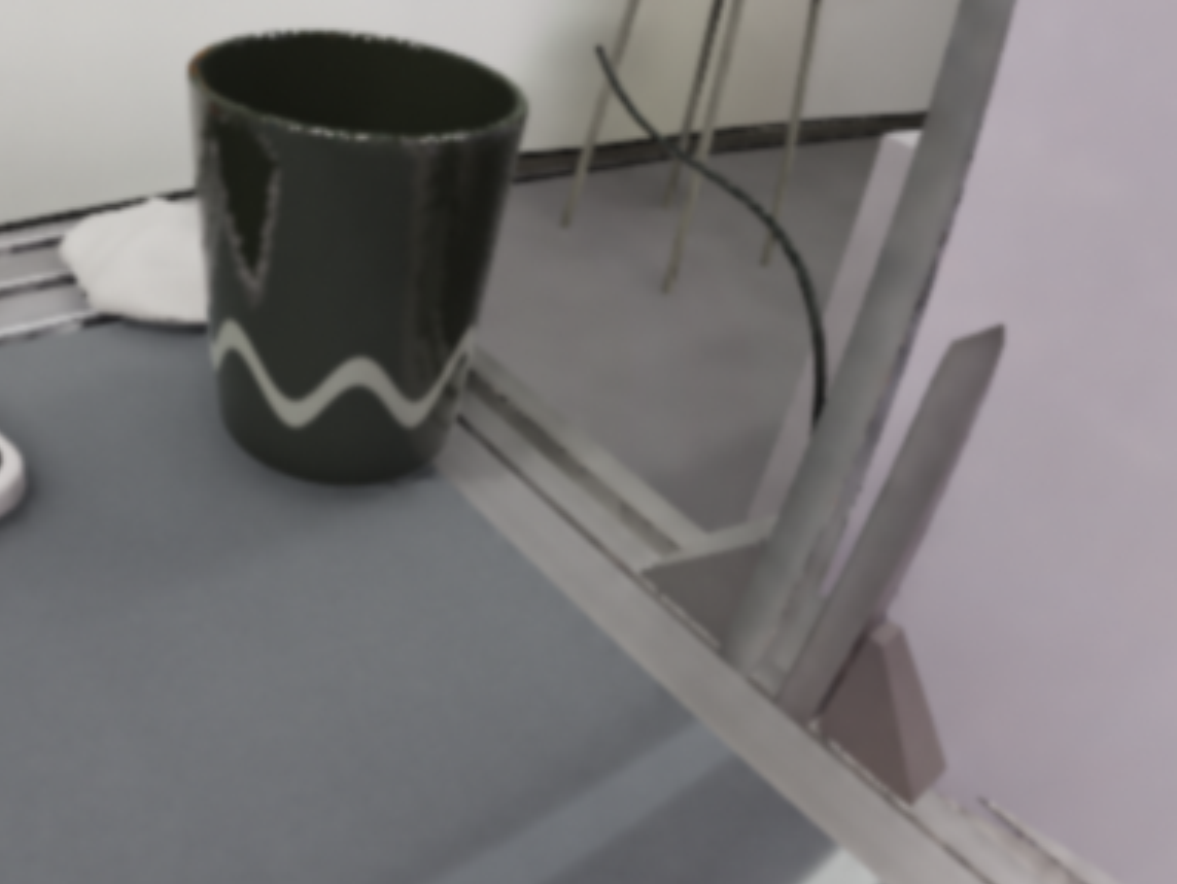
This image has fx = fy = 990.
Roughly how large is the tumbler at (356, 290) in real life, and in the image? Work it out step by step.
Actual span: about 12.0 cm
Opposite edges: (356, 34), (356, 485)
Span in the image = 485 - 34 = 451 px
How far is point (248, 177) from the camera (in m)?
0.201
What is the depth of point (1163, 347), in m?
0.133
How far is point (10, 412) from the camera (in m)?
0.251
